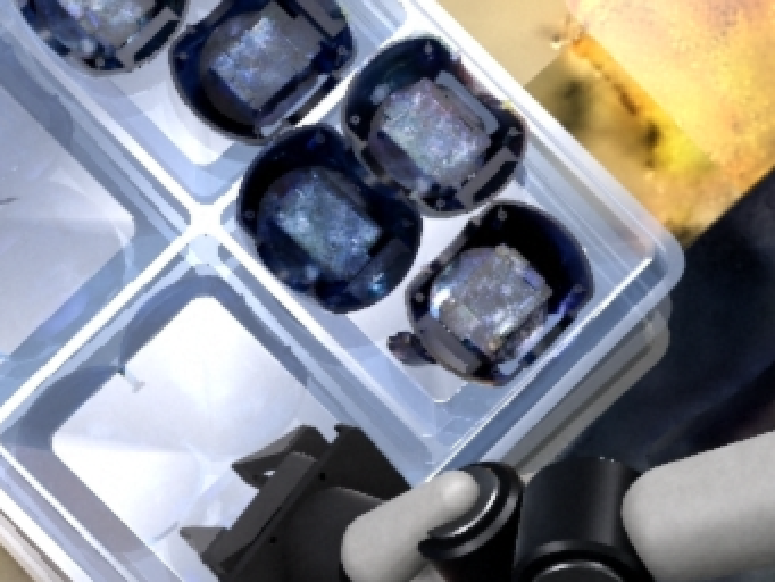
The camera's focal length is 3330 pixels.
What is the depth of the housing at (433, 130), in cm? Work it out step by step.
Actual size ≈ 10.4 cm
Edge pixels: (363, 63), (499, 193)
Apparent size = sqrt((499 - 363)^2 + (193 - 63)^2) = 188 px
Distance = focal length * actual size / apparent size = 3330 * 10.4 / 188 = 184.2 cm
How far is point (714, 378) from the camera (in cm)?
273.1
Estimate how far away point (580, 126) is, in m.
1.97
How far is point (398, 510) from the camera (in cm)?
153.4
